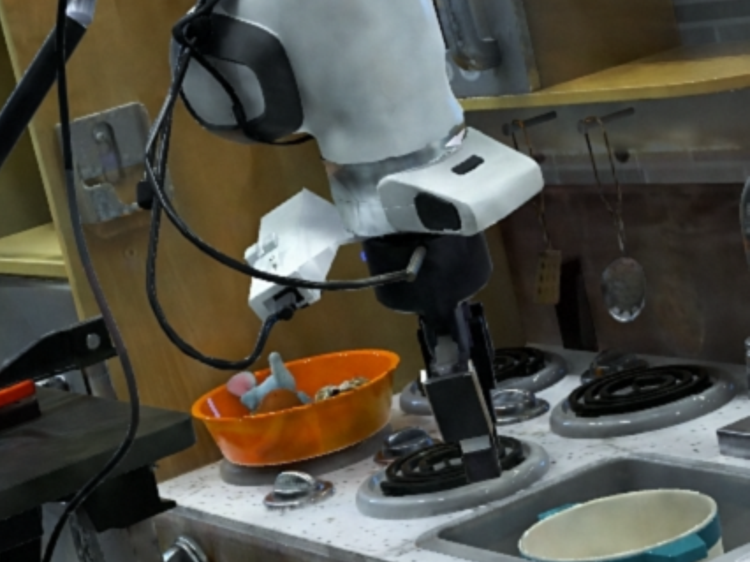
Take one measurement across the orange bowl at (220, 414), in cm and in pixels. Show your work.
Real size: about 13.7 cm
Opposite edges: (209, 432), (392, 387)
Size in the image = sqrt((392 - 209)^2 + (432 - 387)^2) = 188 px
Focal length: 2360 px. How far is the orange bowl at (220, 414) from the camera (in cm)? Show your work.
Distance from the camera = focal length * real size / size in the image = 2360 * 13.7 / 188 = 172.0 cm
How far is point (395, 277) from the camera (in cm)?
134.4
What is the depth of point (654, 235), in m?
1.782
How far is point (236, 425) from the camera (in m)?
1.704
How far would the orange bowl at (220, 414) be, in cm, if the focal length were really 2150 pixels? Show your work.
Distance from the camera = focal length * real size / size in the image = 2150 * 13.7 / 188 = 156.7 cm
